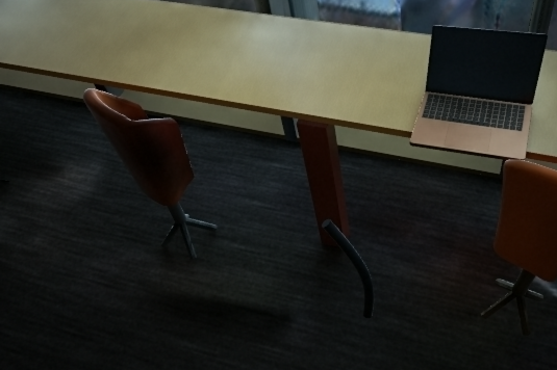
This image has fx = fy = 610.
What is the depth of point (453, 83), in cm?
187.0
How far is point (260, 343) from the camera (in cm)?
224.9
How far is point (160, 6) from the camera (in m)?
2.336
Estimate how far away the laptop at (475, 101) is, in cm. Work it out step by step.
Real span ~ 37.4 cm
Edges: (466, 153), (489, 29)
Span in pixels = sqrt((489 - 466)**2 + (153 - 29)**2) = 126 px
Depth = focal length * real span / span in pixels = 610 * 37.4 / 126 = 181.1 cm
